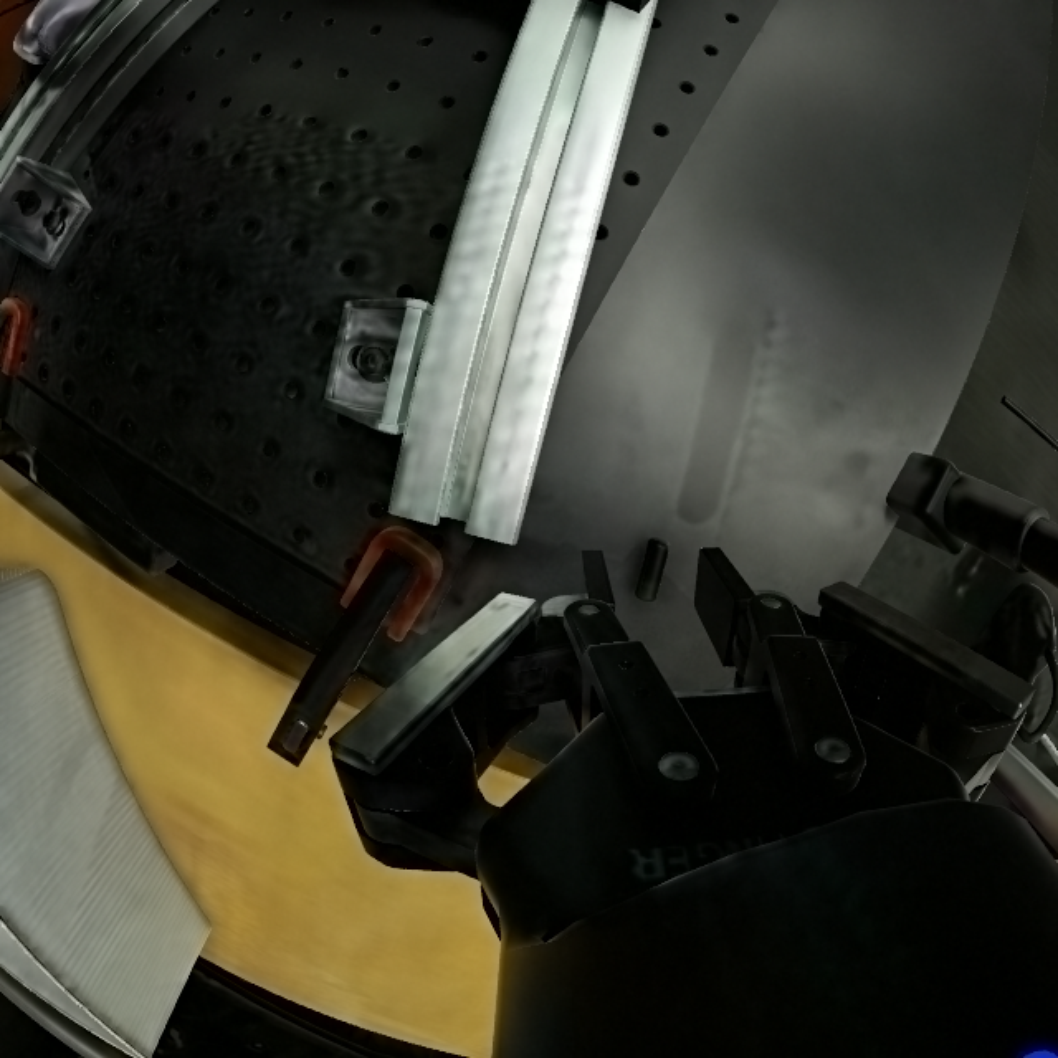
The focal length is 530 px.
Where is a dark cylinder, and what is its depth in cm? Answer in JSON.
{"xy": [660, 546], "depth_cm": 19.4}
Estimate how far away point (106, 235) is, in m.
0.165
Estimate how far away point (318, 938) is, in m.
0.313
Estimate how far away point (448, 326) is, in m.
0.138
